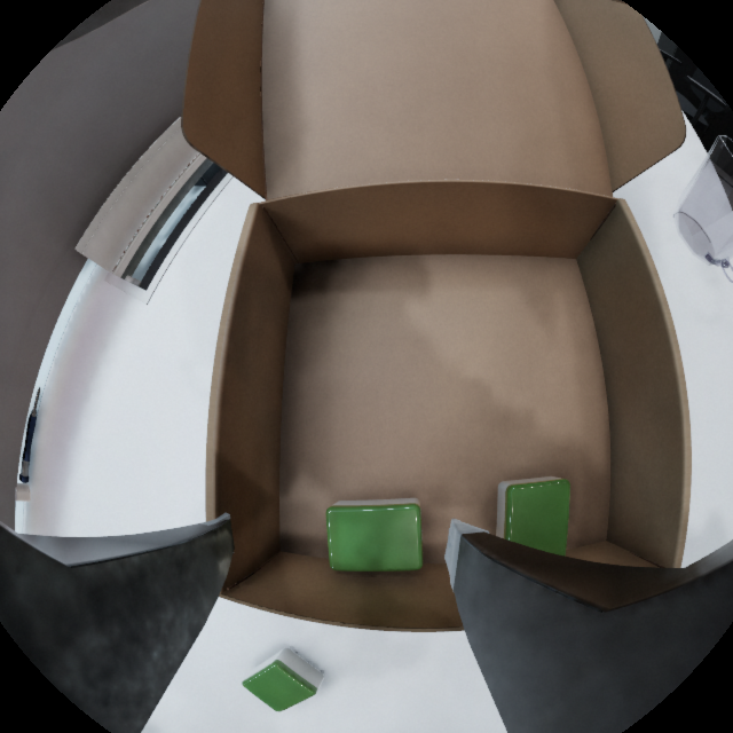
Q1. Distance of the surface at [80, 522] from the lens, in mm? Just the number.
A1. 176

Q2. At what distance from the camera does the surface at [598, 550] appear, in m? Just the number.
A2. 0.111

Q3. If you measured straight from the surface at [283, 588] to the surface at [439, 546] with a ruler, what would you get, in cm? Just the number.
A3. 8.0

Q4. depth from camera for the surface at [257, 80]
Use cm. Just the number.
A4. 11.0

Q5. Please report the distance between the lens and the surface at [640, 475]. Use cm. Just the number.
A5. 10.2

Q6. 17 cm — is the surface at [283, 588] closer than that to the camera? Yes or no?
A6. Yes

